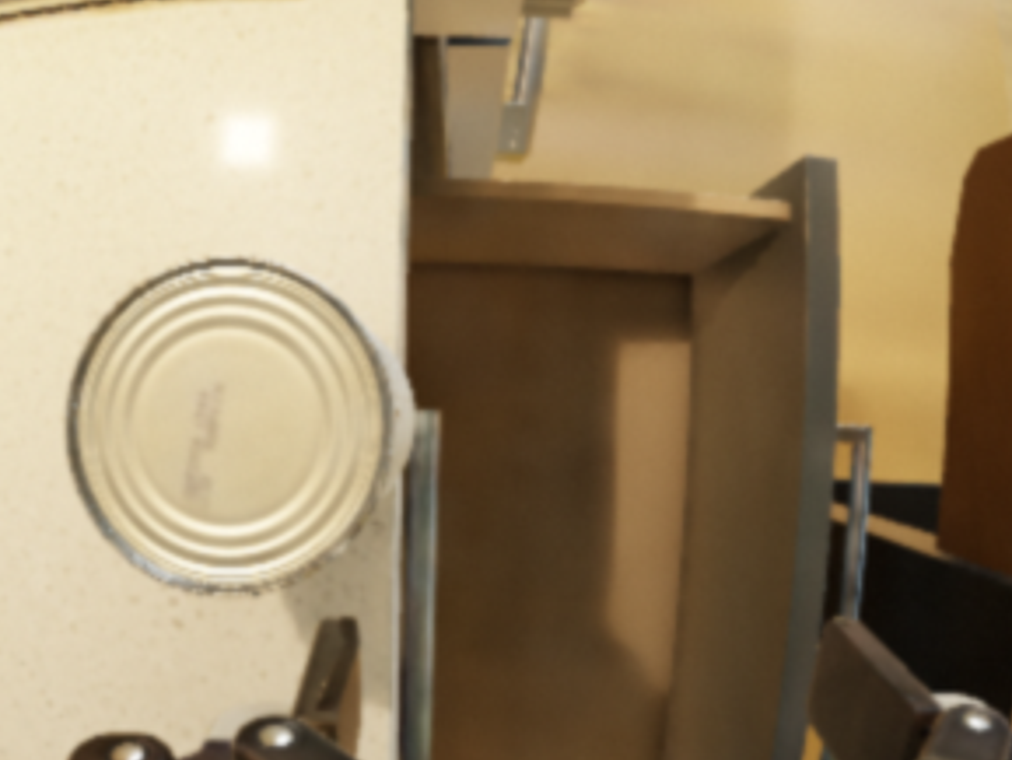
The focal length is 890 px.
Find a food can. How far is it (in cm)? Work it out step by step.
Pixel: (215, 485)
Endpoints: (109, 545), (346, 308)
Apparent size = sqrt((346 - 109)**2 + (545 - 308)**2) = 335 px
Actual size ~ 7.6 cm
Depth = focal length * actual size / apparent size = 890 * 7.6 / 335 = 20.2 cm
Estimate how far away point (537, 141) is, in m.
1.14
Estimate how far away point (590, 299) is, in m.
0.77
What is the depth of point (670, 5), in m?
1.11
